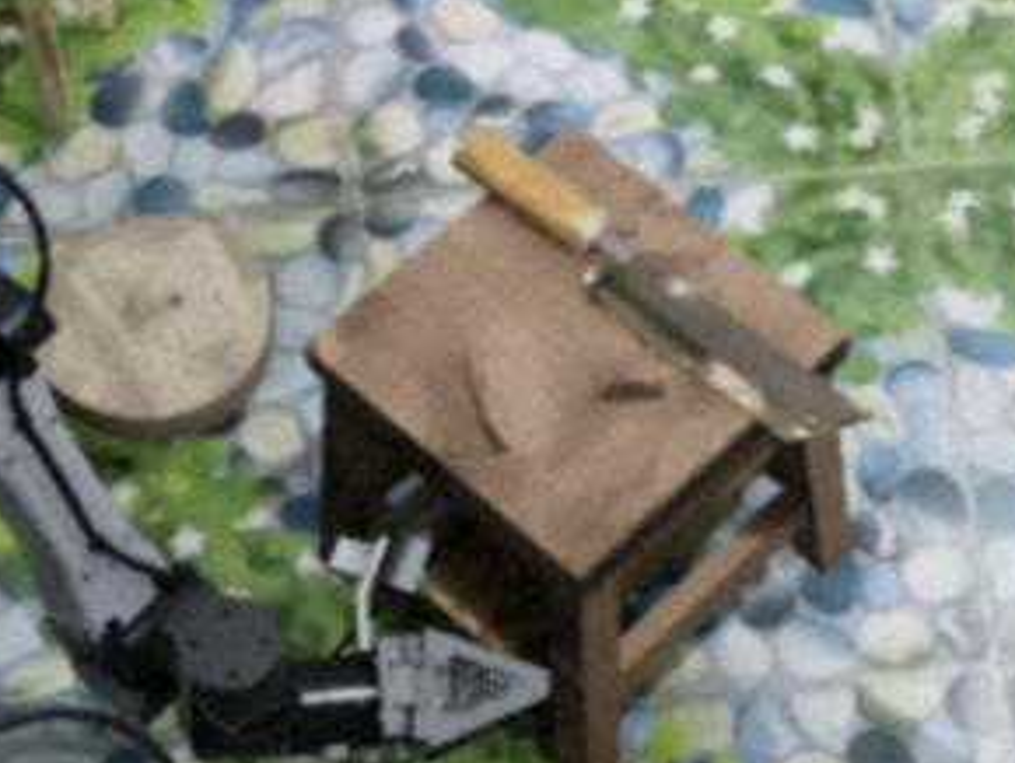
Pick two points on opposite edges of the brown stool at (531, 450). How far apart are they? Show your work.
Real span: about 31.1 cm
Endpoints: (360, 297), (711, 612)
Span in pixels = sqrt((711 - 360)^2 + (612 - 297)^2) = 472 px
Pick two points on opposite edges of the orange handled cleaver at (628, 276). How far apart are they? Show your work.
Real span: about 30.5 cm
Endpoints: (455, 144), (829, 430)
Span in pixels = sqrt((829 - 455)^2 + (430 - 144)^2) = 471 px
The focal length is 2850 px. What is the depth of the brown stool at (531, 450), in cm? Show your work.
Depth = focal length * real span / span in pixels = 2850 * 31.1 / 472 = 187.8 cm
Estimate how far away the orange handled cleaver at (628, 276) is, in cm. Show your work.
Depth = focal length * real span / span in pixels = 2850 * 30.5 / 471 = 184.6 cm
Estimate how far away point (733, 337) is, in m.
1.760
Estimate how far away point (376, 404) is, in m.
1.740
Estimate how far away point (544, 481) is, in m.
1.710
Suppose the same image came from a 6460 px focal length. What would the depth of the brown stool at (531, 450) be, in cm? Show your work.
Depth = focal length * real span / span in pixels = 6460 * 31.1 / 472 = 425.6 cm
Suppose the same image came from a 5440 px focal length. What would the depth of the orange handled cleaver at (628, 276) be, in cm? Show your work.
Depth = focal length * real span / span in pixels = 5440 * 30.5 / 471 = 352.3 cm
